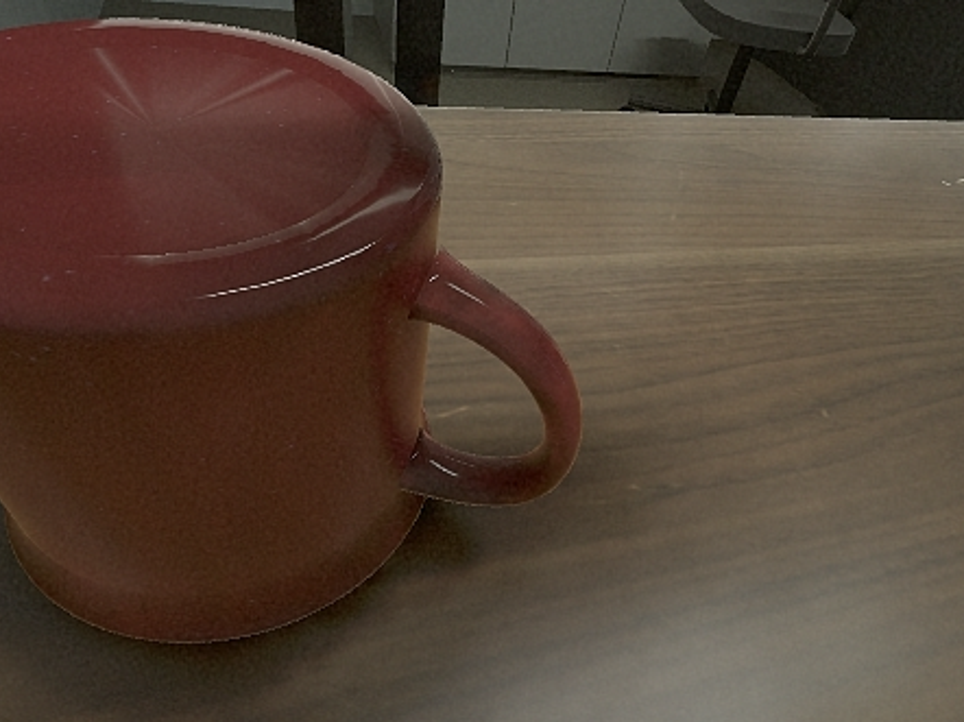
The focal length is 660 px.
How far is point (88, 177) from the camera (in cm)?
8.6
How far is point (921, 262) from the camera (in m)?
0.264
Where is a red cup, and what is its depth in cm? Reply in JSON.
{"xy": [131, 230], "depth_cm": 8.0}
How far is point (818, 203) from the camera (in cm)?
28.3
